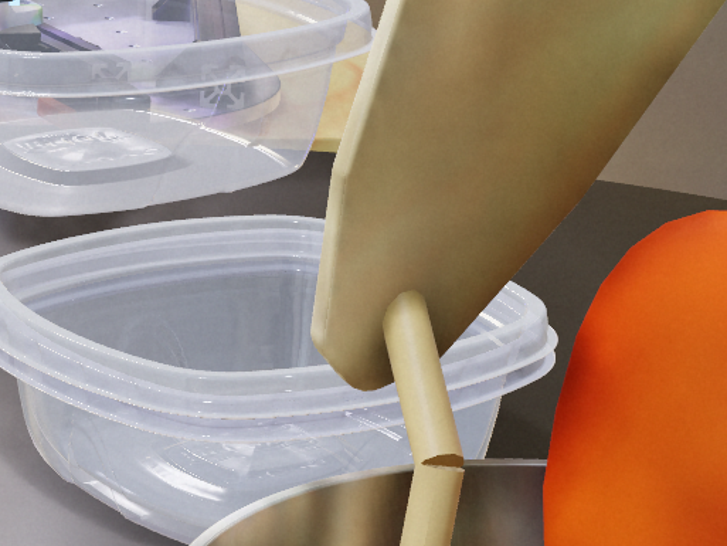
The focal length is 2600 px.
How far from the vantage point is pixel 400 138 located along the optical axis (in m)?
0.459

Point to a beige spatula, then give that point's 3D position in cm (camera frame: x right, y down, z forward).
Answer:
(485, 114), at (2.2, -2.8, 46.7)

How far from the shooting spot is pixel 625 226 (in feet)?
3.979

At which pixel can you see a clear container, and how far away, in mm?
(74, 316), 915 mm

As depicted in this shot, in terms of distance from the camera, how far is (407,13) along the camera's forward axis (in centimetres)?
45.0

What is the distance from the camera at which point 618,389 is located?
0.464m

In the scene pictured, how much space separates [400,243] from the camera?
468mm

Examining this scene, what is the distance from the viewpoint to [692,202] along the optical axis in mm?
1260

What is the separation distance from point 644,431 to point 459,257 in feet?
0.154

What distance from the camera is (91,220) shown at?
3.853 ft

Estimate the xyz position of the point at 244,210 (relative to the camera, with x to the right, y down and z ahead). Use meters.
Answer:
(-0.055, -0.029, 1.204)

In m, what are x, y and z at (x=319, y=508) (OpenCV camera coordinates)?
(-0.008, 0.041, 0.457)

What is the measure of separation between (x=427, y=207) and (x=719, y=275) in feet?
0.174

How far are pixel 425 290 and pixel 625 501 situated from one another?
2.08 inches

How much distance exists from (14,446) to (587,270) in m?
0.330

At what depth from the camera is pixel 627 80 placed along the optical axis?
48.0 centimetres
